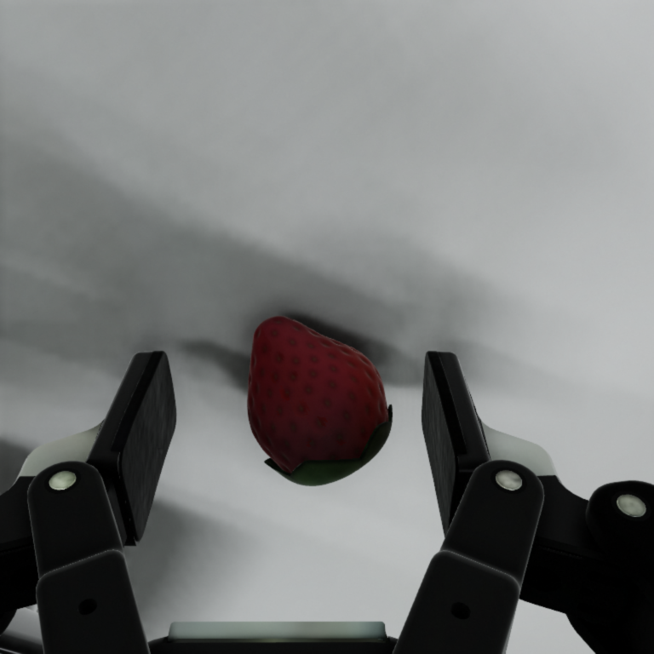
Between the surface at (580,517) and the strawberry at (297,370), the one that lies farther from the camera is the strawberry at (297,370).
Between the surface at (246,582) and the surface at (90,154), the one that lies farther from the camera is the surface at (246,582).
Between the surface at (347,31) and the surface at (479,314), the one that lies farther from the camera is the surface at (479,314).
